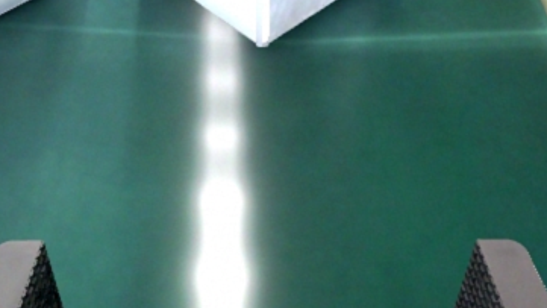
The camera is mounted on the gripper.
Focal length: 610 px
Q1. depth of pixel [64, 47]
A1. 273 mm, roughly.

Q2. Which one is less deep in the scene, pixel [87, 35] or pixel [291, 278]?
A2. Pixel [291, 278] is closer to the camera.

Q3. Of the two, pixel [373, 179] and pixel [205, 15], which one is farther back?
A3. pixel [205, 15]

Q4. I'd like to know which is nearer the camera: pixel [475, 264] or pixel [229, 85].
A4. Pixel [475, 264], by the look of it.

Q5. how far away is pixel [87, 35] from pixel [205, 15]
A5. Around 55 mm.

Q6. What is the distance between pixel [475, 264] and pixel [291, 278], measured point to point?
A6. About 115 mm.

